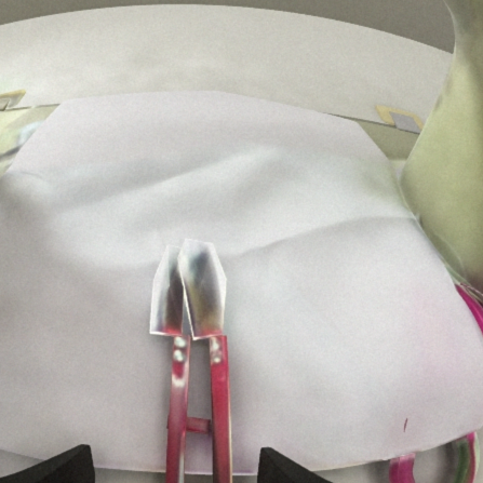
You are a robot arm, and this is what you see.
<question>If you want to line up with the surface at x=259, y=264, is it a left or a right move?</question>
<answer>Relative to the gripper, the surface at x=259, y=264 is on the right.</answer>
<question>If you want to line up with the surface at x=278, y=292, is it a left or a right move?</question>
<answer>Relative to the gripper, the surface at x=278, y=292 is on the right.</answer>
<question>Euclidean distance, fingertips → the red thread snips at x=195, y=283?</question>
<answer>Distance from the claw tips to the red thread snips at x=195, y=283 is estimated at 0.063 m.</answer>
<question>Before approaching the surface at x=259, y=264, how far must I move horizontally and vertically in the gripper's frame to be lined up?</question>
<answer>The alignment correction needed for the surface at x=259, y=264 in the gripper frame is 0.032 m to the right and 0.053 m up.</answer>
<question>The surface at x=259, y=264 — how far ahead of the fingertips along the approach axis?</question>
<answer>The forward offset of the surface at x=259, y=264 from the gripper's fingertips along the approach axis is 0.052 m.</answer>
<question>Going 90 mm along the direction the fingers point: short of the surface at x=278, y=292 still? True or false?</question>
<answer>false</answer>
